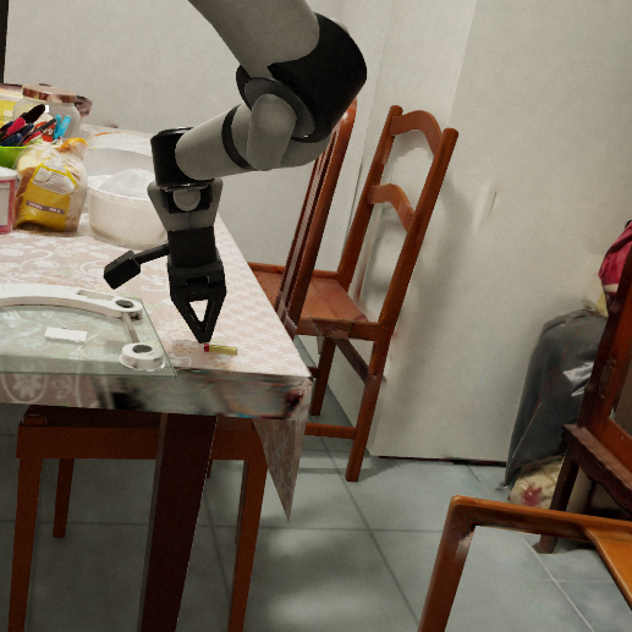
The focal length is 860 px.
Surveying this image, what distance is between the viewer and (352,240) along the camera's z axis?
2.620 m

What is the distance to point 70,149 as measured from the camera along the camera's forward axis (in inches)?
57.65

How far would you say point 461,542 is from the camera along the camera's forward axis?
1.459 m

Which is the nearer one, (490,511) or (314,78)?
(314,78)

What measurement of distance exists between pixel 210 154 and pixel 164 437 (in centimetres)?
54.1

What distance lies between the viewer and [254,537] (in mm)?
1645

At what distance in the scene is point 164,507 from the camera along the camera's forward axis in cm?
127.5

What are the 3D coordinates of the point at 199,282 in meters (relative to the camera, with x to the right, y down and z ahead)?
(-0.141, -0.040, 1.043)

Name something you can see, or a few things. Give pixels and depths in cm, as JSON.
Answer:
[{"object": "food bag", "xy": [38, 168], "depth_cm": 141.2}]

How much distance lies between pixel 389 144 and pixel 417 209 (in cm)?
41.0

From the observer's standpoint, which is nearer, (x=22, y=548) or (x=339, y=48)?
(x=339, y=48)

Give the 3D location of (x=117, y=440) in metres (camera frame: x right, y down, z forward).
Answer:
(-0.341, 0.215, 1.480)

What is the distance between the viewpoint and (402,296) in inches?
89.37

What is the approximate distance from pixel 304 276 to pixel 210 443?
13.90 inches

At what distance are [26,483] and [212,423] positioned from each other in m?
0.428

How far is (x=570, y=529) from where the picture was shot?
1.456 meters

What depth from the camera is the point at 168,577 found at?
4.342 ft

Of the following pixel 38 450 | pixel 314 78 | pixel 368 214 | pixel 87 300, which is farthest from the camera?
pixel 368 214
